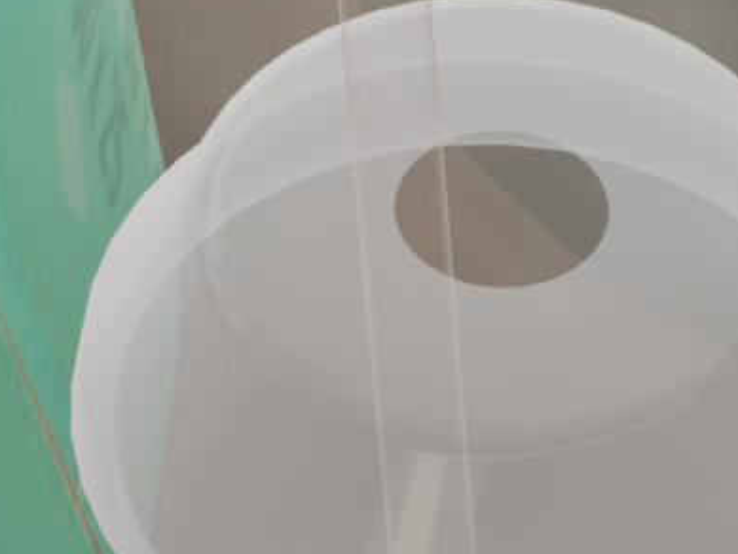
Q: Find the distance between pixel column 40, row 389 and the camera. Tell me briefly.
A: 89.8cm from the camera.
Q: Not the pixel distance, the real one: how far is pixel column 84, row 255 from pixel column 93, row 262? Tell me briefly.
A: Close to 0.7cm.
Q: What is the distance between the camera and pixel column 93, row 262? Answer in a sentence.
A: It's about 92.7cm away.
Q: How far away from the viewer does pixel column 46, row 33 sit? Answer in a sentence.
A: Pixel column 46, row 33 sits about 87.7cm away.
Q: Along the viewing direction, how far away is pixel column 44, row 386? Tell me briefly.
A: Approximately 90.0cm.
